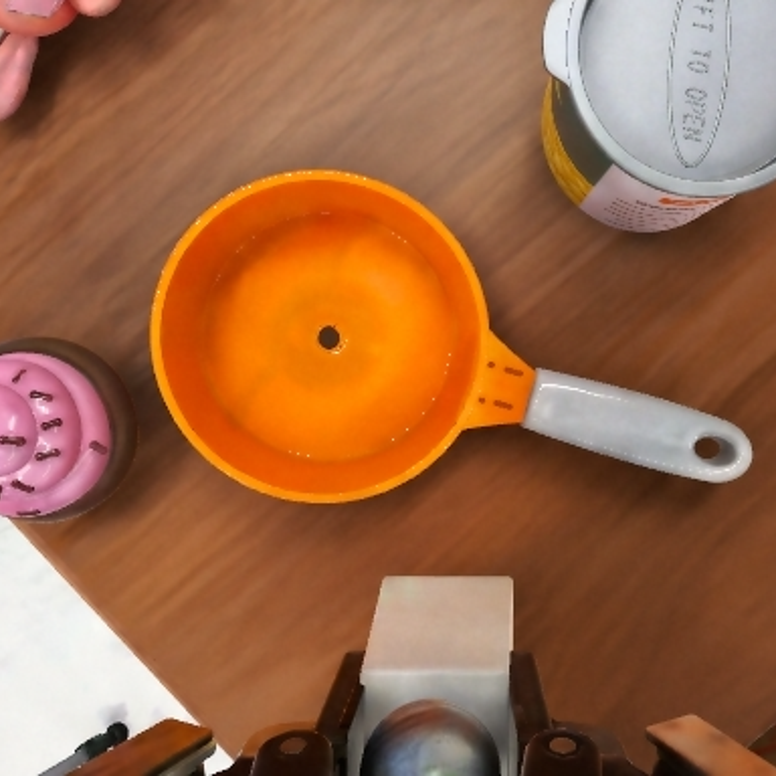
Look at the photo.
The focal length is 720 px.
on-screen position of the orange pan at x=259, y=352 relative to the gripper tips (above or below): above
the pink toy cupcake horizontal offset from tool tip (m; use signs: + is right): -0.106
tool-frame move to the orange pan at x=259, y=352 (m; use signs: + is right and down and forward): -0.057, -0.075, 0.060
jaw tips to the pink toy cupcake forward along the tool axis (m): 0.021
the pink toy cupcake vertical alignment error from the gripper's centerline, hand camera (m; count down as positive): -0.062
